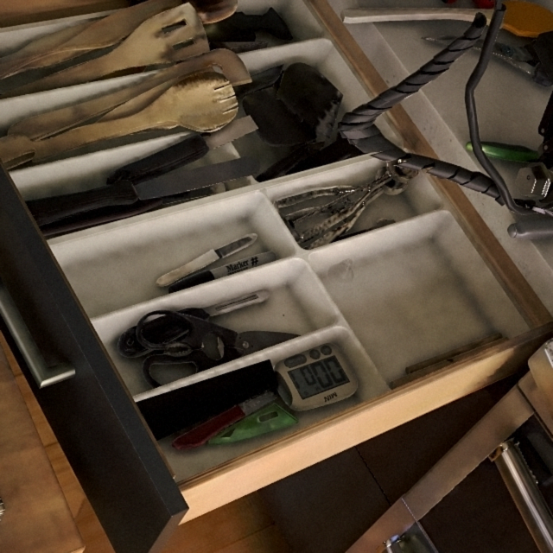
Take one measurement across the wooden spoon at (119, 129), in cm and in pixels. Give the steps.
Real span: about 24.8 cm
Opposite edges: (32, 159), (234, 92)
Apparent span = sqrt((234 - 32)^2 + (159 - 92)^2) = 213 px
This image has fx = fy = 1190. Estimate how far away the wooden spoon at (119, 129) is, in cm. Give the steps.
Depth = focal length * real span / apparent span = 1190 * 24.8 / 213 = 138.6 cm
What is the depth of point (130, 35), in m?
1.380
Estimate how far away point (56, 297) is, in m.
1.090
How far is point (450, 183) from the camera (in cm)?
142.9
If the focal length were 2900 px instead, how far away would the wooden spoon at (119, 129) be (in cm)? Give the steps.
Depth = focal length * real span / apparent span = 2900 * 24.8 / 213 = 337.7 cm
